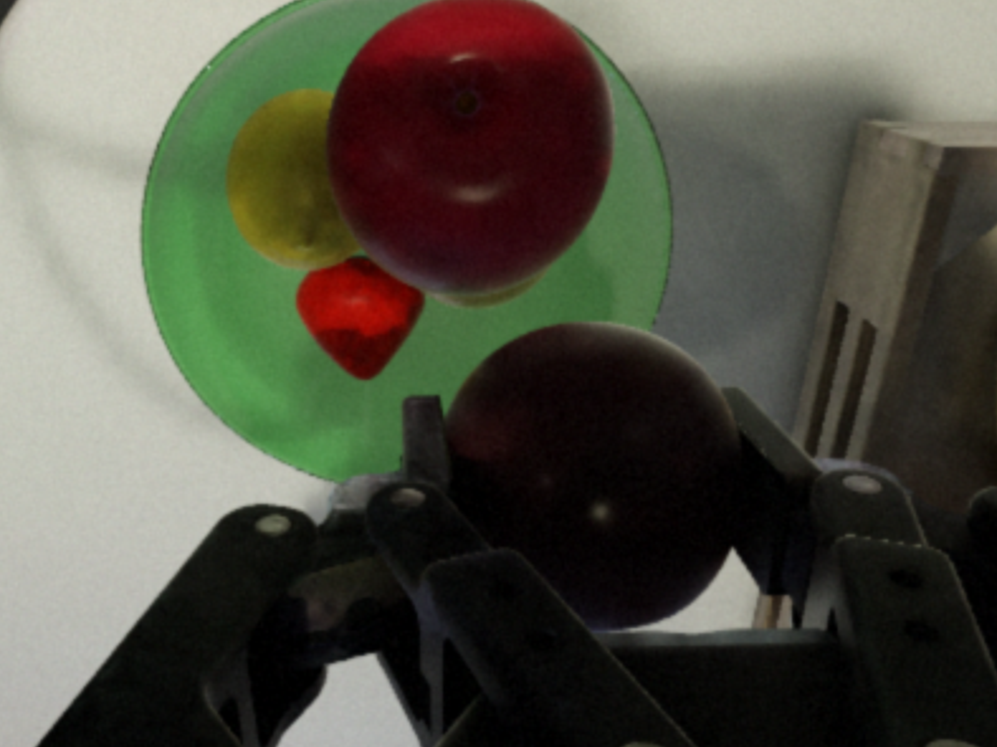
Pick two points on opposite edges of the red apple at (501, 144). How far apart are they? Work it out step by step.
True size ≈ 7.0 cm
Opposite edges: (324, 144), (614, 144)
Apparent size = 614 - 324 = 290 px
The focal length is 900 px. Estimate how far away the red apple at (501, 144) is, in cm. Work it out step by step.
Distance = focal length · true size / apparent size = 900 · 7.0 / 290 = 21.7 cm
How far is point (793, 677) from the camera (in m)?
0.092
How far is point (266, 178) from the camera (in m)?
0.263
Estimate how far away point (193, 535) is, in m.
0.399
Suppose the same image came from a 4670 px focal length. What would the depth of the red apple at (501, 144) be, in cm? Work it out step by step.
Distance = focal length · true size / apparent size = 4670 · 7.0 / 290 = 112.7 cm
